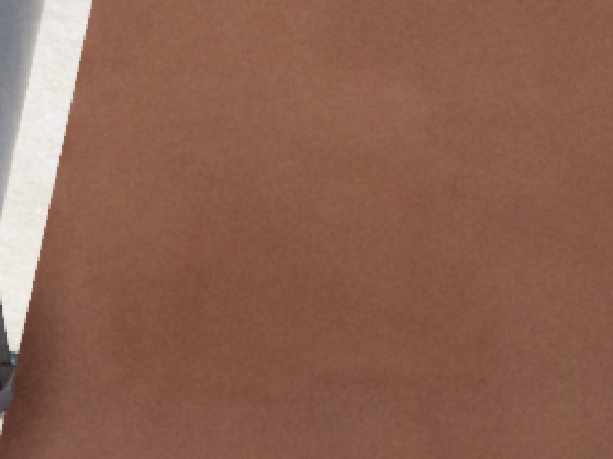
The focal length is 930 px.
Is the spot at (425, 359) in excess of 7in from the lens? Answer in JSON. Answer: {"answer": false}
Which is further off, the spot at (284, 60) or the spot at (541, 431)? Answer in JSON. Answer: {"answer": "spot at (284, 60)"}
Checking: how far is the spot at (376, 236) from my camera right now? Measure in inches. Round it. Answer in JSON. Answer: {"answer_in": 4}
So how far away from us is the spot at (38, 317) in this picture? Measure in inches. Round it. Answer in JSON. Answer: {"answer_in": 4}
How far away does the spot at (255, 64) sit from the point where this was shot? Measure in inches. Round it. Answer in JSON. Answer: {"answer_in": 5}
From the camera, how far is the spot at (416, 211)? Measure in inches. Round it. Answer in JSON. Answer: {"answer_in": 4}
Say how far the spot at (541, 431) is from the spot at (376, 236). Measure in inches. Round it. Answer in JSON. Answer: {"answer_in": 1}
